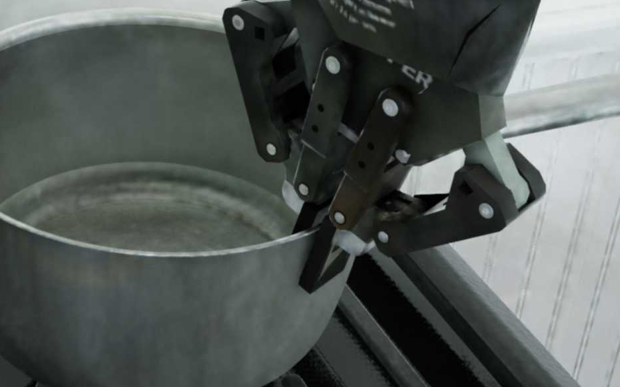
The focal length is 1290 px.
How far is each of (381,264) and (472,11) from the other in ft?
1.153

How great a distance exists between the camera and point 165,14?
0.605m

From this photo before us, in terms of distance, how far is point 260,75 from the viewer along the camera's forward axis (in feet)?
1.504

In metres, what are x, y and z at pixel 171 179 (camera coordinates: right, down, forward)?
(-0.069, -0.007, 0.643)

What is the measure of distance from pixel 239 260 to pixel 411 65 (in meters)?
0.112

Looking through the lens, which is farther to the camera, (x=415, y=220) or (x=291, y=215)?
(x=291, y=215)

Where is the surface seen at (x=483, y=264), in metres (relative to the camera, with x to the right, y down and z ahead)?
(0.151, 0.062, 1.123)

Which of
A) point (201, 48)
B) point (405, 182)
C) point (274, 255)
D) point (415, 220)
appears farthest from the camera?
point (405, 182)

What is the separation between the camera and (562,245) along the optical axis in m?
1.155

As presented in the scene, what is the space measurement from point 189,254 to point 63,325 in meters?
0.065

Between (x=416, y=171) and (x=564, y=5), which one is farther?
(x=416, y=171)

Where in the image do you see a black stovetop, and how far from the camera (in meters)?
[452,280], 0.649 meters

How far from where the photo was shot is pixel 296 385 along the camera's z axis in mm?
575

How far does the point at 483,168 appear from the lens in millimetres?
419

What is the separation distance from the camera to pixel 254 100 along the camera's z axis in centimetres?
46.5

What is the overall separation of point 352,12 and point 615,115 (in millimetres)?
227

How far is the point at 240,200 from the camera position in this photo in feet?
2.093

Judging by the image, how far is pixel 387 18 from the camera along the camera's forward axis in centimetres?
38.4
